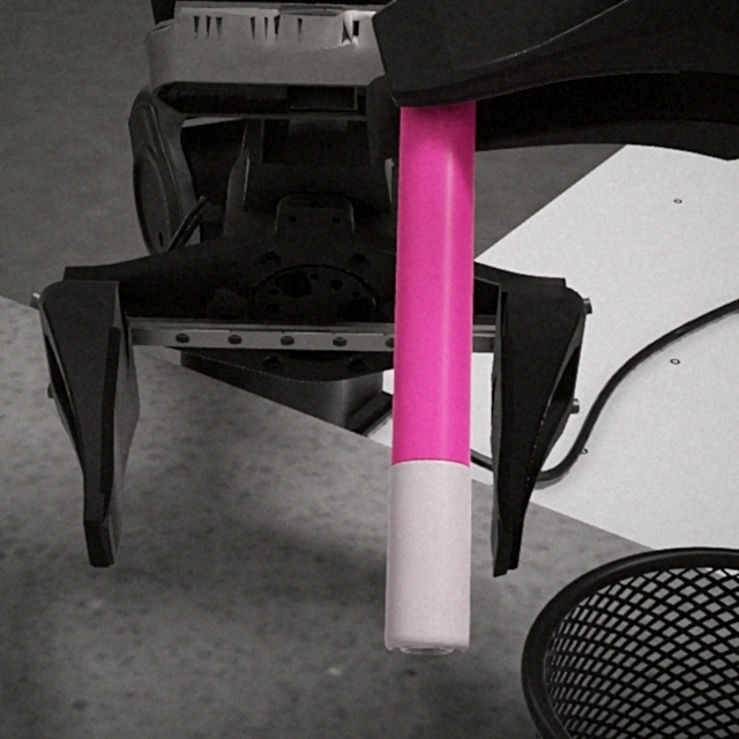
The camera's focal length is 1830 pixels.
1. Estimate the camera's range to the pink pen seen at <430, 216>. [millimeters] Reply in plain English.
The range from the camera to the pink pen seen at <430, 216> is 368 millimetres.
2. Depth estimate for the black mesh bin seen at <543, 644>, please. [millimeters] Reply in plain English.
The camera depth at the black mesh bin seen at <543, 644> is 403 millimetres.
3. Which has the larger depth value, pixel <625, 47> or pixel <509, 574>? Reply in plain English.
Seen from the camera, of pixel <625, 47> and pixel <509, 574> the further one is pixel <509, 574>.
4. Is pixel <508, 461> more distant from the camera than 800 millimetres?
no
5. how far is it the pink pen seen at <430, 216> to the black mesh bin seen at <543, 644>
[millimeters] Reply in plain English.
The direct distance between the pink pen seen at <430, 216> and the black mesh bin seen at <543, 644> works out to 101 millimetres.
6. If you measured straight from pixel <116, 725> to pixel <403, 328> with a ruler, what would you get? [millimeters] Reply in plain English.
In the real scene, pixel <116, 725> and pixel <403, 328> are separated by 207 millimetres, point to point.
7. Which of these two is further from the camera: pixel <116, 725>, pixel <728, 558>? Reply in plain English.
Seen from the camera, of pixel <116, 725> and pixel <728, 558> the further one is pixel <116, 725>.
